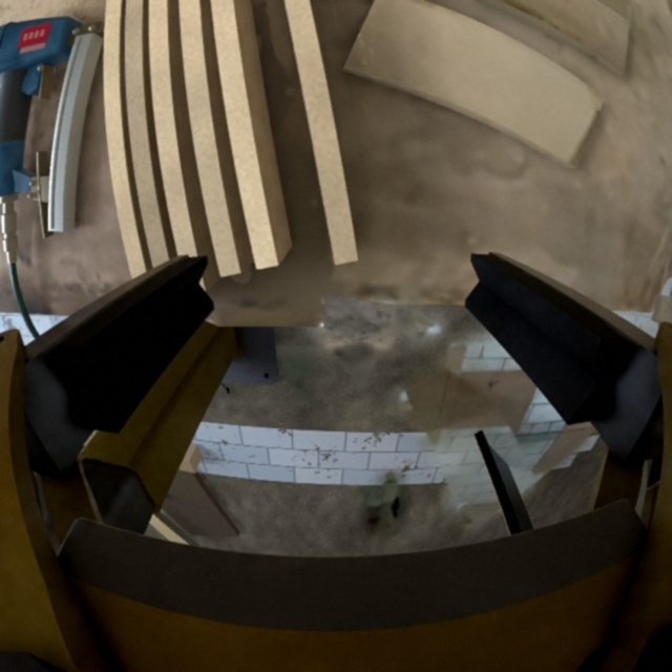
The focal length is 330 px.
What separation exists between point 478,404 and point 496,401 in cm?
8.9

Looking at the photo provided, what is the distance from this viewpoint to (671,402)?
2.3 centimetres

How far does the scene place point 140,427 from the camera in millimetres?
593

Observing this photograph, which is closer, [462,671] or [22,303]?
[462,671]

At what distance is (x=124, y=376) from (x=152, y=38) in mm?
202

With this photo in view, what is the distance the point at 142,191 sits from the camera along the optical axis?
0.16 m

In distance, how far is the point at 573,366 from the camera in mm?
58

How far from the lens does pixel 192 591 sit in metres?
0.01

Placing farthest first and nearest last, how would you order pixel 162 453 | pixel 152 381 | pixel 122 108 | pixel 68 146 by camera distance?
pixel 162 453
pixel 68 146
pixel 122 108
pixel 152 381

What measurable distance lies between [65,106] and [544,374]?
0.34 m

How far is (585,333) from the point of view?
1.99 inches

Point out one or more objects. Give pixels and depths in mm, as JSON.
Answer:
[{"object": "black slab", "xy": [505, 490], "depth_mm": 1089}, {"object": "teal air hose", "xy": [14, 278], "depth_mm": 213}, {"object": "beige wooden strip", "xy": [315, 66], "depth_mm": 132}, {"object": "short beige offcut", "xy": [421, 62], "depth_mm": 160}, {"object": "blue pneumatic nailer", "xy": [76, 88], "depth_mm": 147}]

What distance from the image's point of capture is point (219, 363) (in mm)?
1003

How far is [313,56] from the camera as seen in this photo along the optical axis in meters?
0.13

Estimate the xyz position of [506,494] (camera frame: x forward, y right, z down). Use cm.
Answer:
(107.6, 67.4, 62.4)

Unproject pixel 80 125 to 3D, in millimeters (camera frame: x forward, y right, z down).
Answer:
(172, -209, -172)
